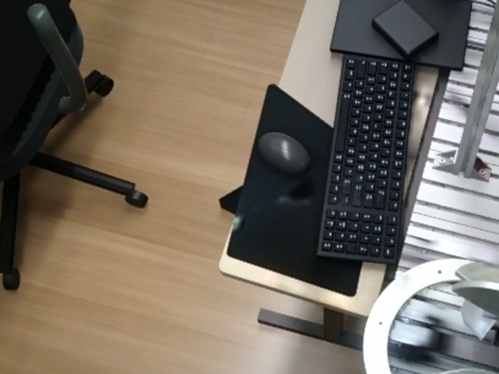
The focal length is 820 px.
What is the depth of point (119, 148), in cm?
221.2
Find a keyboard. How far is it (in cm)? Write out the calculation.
Location: (361, 160)
Opposite edges: (329, 155), (405, 163)
Apparent size = √((405 - 329)² + (163 - 155)²) = 76 px
Physical size ≈ 12.6 cm
Distance from the camera = focal length · physical size / apparent size = 820 · 12.6 / 76 = 135.9 cm
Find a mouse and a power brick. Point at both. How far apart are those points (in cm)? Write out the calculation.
Mouse: at (289, 161), depth ≈ 135.1 cm
Power brick: at (394, 25), depth ≈ 142.6 cm
Gap across the image ≈ 30.1 cm
Depth gap = 142.6 - 135.1 = 7.5 cm
Total distance = √(gap across the image² + depth gap²) = √(30.1² + 7.5²) = 31.0 cm
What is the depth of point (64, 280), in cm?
206.8
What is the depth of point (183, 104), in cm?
226.5
